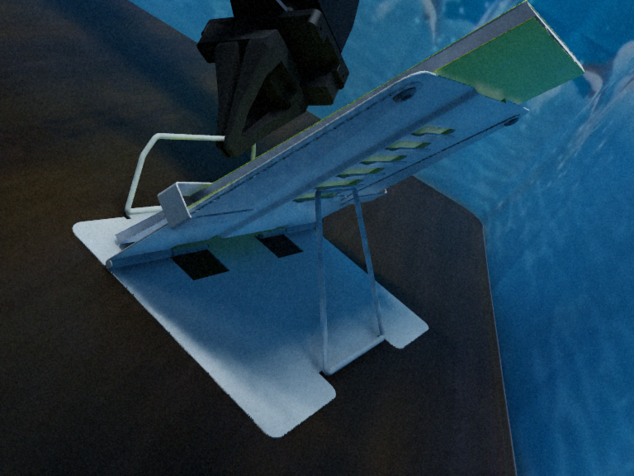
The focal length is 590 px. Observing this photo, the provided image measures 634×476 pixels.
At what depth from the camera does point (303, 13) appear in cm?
40.8

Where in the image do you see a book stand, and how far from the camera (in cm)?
[233, 327], 31.9 cm

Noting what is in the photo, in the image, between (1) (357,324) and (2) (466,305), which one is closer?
(1) (357,324)

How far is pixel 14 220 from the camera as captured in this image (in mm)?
303

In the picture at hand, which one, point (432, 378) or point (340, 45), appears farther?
point (340, 45)

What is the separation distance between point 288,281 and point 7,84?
24.8 centimetres

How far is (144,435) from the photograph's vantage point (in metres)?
0.234

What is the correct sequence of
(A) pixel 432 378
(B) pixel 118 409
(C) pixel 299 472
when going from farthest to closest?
(A) pixel 432 378
(C) pixel 299 472
(B) pixel 118 409

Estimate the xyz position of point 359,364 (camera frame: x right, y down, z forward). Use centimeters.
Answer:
(2.6, 7.6, 35.5)

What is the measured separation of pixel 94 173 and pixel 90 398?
190 mm

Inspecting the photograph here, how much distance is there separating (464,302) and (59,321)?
1.176 feet

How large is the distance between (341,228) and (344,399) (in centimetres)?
22.3

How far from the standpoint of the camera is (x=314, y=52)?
0.436 meters

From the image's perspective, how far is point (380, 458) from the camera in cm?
29.4

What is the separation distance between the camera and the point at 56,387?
0.759ft

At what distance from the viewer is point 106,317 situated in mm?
278

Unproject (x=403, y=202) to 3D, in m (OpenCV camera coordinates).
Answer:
(0.100, -0.042, 0.684)

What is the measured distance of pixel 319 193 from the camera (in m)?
0.331
